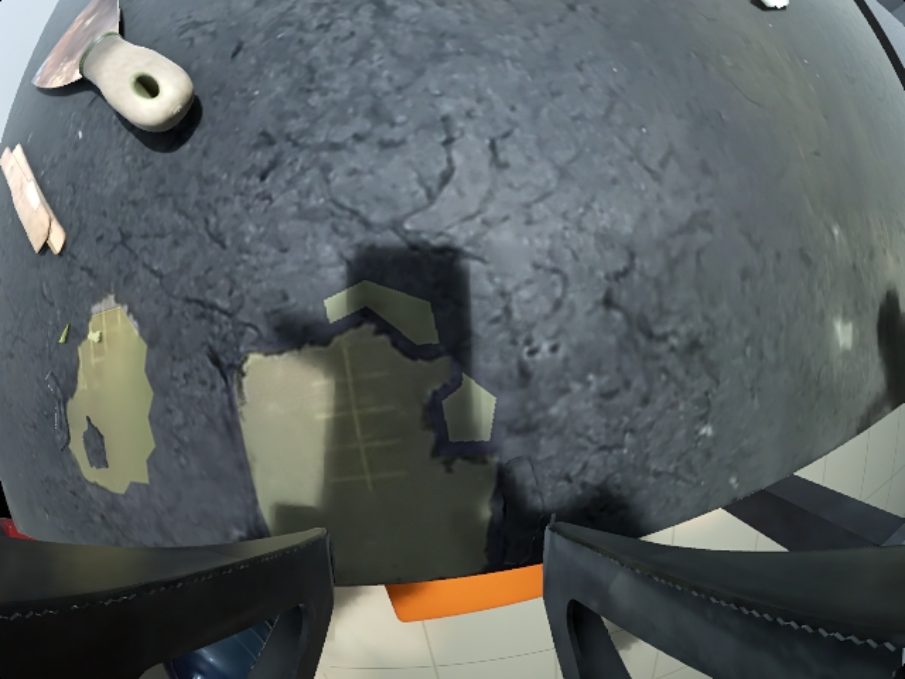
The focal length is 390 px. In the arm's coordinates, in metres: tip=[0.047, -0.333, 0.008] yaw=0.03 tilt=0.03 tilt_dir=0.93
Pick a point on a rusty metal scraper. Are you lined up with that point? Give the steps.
Rusty metal scraper: pixel (113, 64)
Where the gripper would land: (441, 485)
Error right in the picture ≈ -0.134 m
Error up in the picture ≈ 0.155 m
Picture right, in the arm's axes = (cos(yaw), sin(yaw)) = (cos(0.03), sin(0.03)) = (1.000, 0.030)
Picture up, in the arm's axes = (-sin(yaw), cos(yaw)) = (-0.030, 1.000)
Move = error right * picture right + error up * picture up = -0.134 * (1.000, 0.030) + 0.155 * (-0.030, 1.000) = (-0.139, 0.151) m
Target = tip + move = (0.047, -0.333) + (-0.139, 0.151) = (-0.092, -0.182) m
Length of the move = sqrt((-0.139)^2 + 0.151^2) = 0.205 m
Lined up (within 0.02 m)? 0.205 >= 0.02, so no
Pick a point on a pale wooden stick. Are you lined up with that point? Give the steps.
Pale wooden stick: pixel (37, 214)
Where the gripper would land: (441, 485)
Error right in the picture ≈ -0.196 m
Error up in the picture ≈ 0.104 m
Picture right, in the arm's axes = (cos(yaw), sin(yaw)) = (cos(0.03), sin(0.03)) = (1.000, 0.030)
Picture up, in the arm's axes = (-sin(yaw), cos(yaw)) = (-0.030, 1.000)
Move = error right * picture right + error up * picture up = -0.196 * (1.000, 0.030) + 0.104 * (-0.030, 1.000) = (-0.199, 0.098) m
Target = tip + move = (0.047, -0.333) + (-0.199, 0.098) = (-0.152, -0.235) m
Length of the move = sqrt((-0.199)^2 + 0.098^2) = 0.222 m
Lined up (within 0.02 m)? 0.222 >= 0.02, so no
